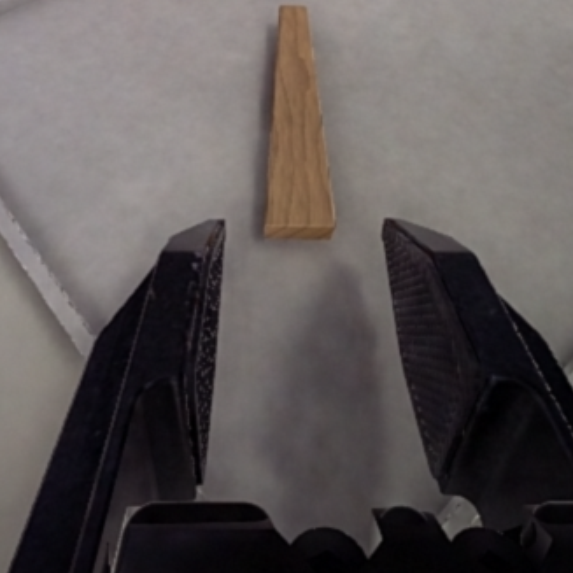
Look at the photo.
Let me know the depth of point (x=242, y=451). I need it in cm.
10.7 cm
I want to know how far the wedge near (x=302, y=186) is from the camera. I need it in cm.
12.2 cm
Compute the depth of point (x=407, y=113) in camera coordinates. I need it in cm.
14.2 cm
Which is nearer to us in this shot, point (x=428, y=316) or point (x=537, y=172)?
Point (x=428, y=316)
For this image, is point (x=216, y=568) less than 6 cm away from the camera? (Y/N)
Y
